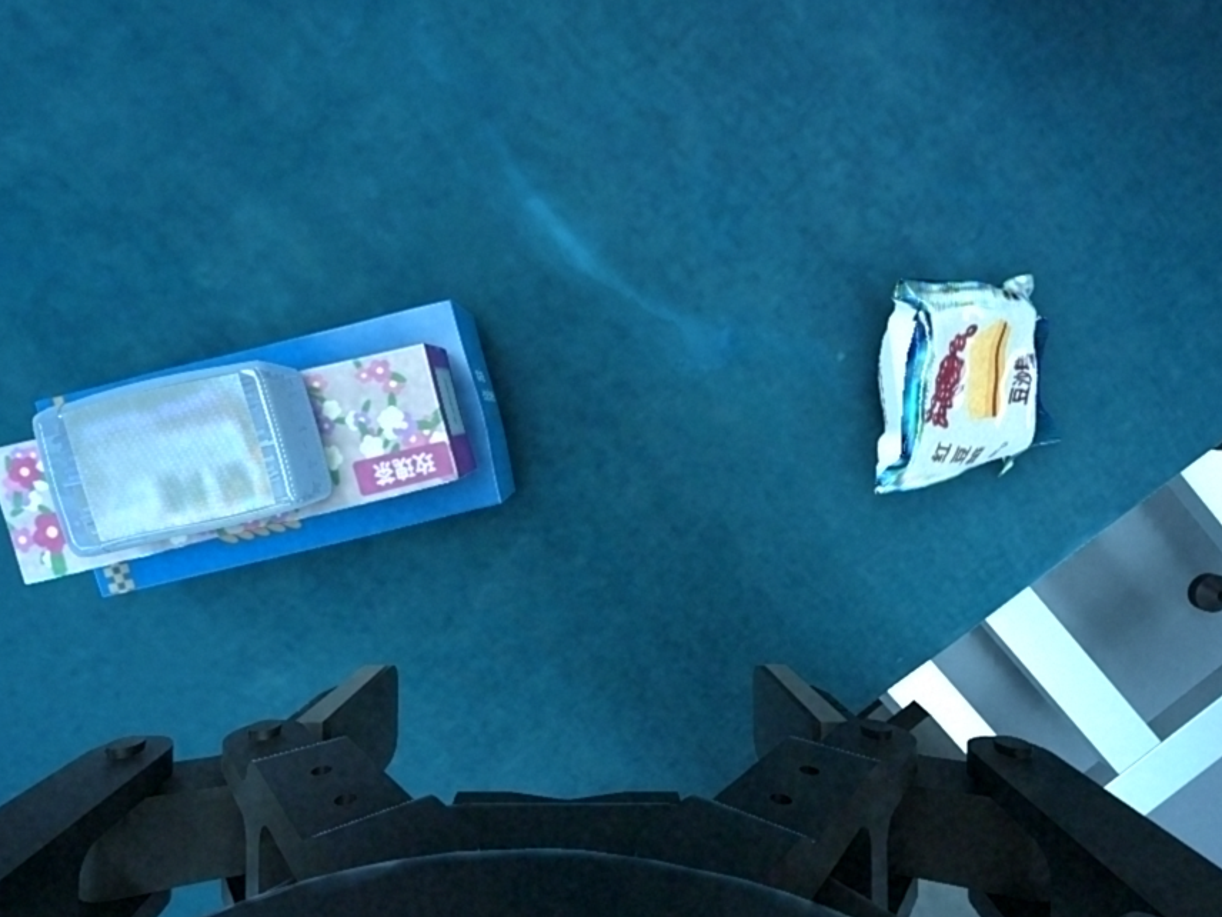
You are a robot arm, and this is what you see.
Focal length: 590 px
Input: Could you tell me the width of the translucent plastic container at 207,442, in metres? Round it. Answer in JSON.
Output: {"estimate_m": 0.06}
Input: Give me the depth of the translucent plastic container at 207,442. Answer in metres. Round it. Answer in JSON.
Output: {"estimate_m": 0.21}
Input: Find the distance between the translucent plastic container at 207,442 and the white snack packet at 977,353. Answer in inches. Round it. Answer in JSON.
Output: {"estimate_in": 13}
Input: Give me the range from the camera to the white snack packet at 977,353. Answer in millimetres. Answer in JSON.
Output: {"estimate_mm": 287}
